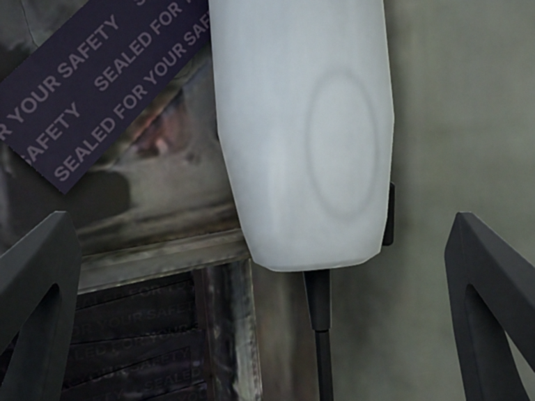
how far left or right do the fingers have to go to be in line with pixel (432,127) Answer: right 5.8 centimeters
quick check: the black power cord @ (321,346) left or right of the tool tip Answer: right
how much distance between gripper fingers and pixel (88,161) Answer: 8.6 centimeters
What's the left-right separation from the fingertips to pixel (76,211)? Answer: left 6.1 centimeters
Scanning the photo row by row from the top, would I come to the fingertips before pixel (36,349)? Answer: yes
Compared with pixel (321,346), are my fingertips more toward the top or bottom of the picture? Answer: top
